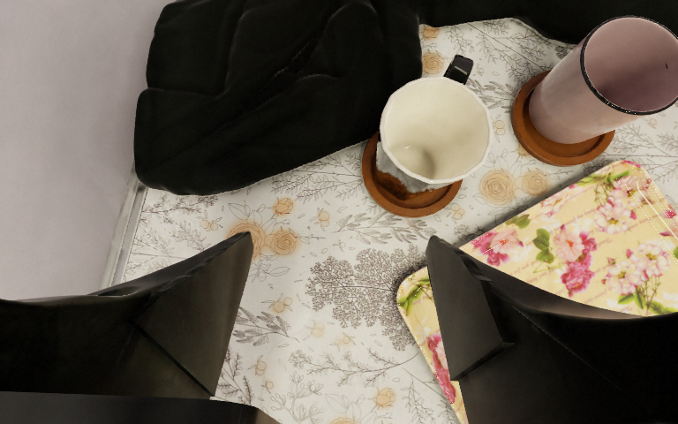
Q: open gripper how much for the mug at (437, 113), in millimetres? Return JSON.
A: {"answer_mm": 88}
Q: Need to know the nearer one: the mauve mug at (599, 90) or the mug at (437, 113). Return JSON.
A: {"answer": "mug"}
